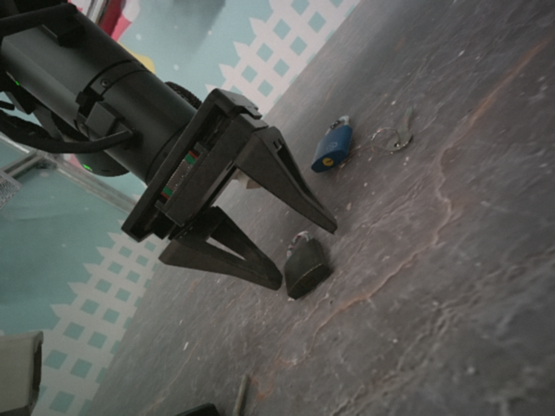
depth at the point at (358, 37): 43cm
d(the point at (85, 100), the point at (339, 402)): 19cm
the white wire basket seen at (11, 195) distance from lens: 57cm
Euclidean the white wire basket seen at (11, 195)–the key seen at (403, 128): 72cm
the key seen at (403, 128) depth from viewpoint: 20cm
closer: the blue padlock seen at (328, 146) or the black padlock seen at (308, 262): the black padlock
